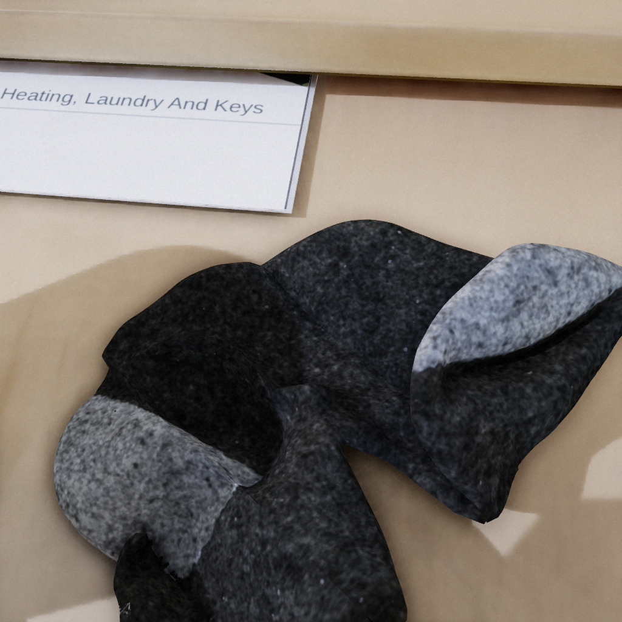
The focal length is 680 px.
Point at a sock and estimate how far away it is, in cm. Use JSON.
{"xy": [347, 318], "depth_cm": 18.1}
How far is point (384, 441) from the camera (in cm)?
15.7
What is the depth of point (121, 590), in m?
0.147
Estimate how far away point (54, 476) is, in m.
0.168
